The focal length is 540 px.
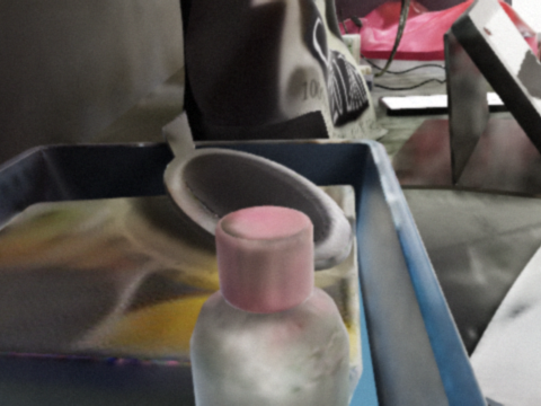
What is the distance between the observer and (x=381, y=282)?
0.807 ft

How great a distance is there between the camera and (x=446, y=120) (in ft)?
2.099

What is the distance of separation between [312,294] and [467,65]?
0.422 meters

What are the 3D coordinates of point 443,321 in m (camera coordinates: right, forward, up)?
(0.051, 0.163, -0.035)

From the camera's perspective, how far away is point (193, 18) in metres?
0.432

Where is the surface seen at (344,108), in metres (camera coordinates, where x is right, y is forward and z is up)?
(0.070, 0.521, 0.090)

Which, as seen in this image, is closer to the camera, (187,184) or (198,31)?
(187,184)

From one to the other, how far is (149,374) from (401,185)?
0.304 metres

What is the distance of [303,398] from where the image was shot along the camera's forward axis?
0.395ft

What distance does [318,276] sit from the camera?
237 millimetres

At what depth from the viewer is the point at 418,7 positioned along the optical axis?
4.407 feet

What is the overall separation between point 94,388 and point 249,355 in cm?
10.4

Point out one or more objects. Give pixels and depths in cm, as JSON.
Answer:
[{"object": "black tablet", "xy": [500, 147], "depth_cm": 53.0}, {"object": "smartphone", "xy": [410, 109], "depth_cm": 67.8}]

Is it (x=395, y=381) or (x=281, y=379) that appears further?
(x=395, y=381)

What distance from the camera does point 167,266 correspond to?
25.0 centimetres

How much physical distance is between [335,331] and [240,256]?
30 mm

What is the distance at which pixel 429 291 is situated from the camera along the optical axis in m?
0.179

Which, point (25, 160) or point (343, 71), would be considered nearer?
point (25, 160)
